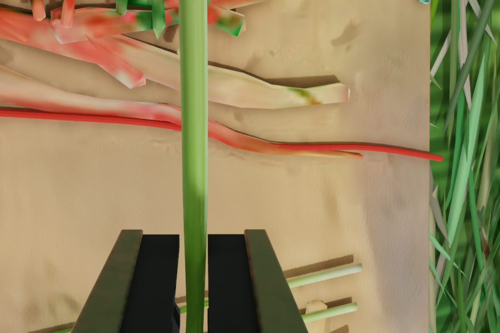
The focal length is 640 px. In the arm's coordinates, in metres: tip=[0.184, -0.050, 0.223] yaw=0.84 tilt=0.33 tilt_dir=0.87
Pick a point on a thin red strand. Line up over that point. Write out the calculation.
Thin red strand: at (104, 120)
Going straight down, the gripper lands at: (77, 120)
Error right in the picture ≈ 0.013 m
Error up in the picture ≈ -0.001 m
Picture right, in the arm's axes = (cos(yaw), sin(yaw)) = (cos(0.84), sin(0.84)) = (0.667, 0.745)
Picture up, in the arm's axes = (-sin(yaw), cos(yaw)) = (-0.745, 0.667)
Move = error right × picture right + error up × picture up = 0.013 × (0.667, 0.745) + (-0.001) × (-0.745, 0.667) = (0.009, 0.009) m
New position = tip + move = (0.184, -0.050) + (0.009, 0.009) = (0.193, -0.041) m
Distance to move = √(0.009² + 0.009²) = 0.013 m
Lined up before moving (within 0.02 m)? 0.013 < 0.02, so yes
